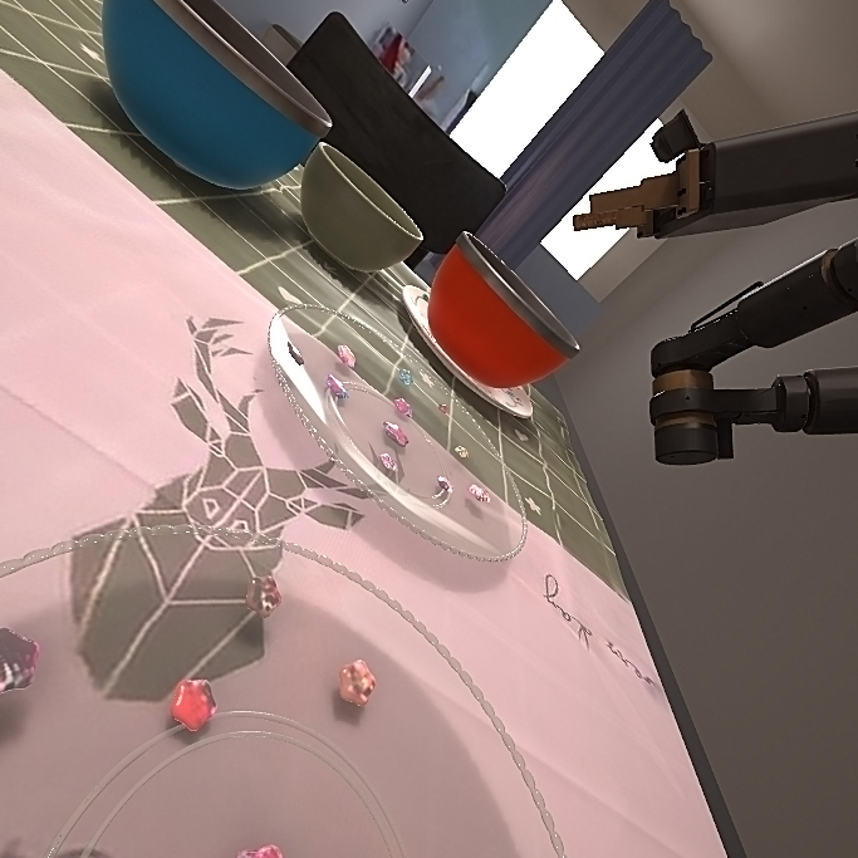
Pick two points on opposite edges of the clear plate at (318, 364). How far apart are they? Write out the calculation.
Actual size ≈ 14.2 cm
Edges: (277, 312), (518, 553)
Size in pixels = sqrt((518 - 277)^2 + (553 - 312)^2) = 341 px
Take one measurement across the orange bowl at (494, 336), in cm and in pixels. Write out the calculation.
Actual size ≈ 10.8 cm
Edges: (437, 271), (543, 377)
Size in pixels = sqrt((543 - 437)^2 + (377 - 271)^2) = 150 px
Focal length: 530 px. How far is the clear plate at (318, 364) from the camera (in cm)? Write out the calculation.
Distance from the camera = focal length * actual size / size in pixels = 530 * 14.2 / 341 = 22.1 cm
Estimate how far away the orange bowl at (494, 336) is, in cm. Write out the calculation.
Distance from the camera = focal length * actual size / size in pixels = 530 * 10.8 / 150 = 38.2 cm
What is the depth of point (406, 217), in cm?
40.8
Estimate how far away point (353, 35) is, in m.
0.864
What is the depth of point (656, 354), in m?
0.647
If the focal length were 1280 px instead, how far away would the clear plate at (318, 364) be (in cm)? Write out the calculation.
Distance from the camera = focal length * actual size / size in pixels = 1280 * 14.2 / 341 = 53.3 cm
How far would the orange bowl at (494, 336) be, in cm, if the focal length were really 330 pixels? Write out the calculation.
Distance from the camera = focal length * actual size / size in pixels = 330 * 10.8 / 150 = 23.8 cm
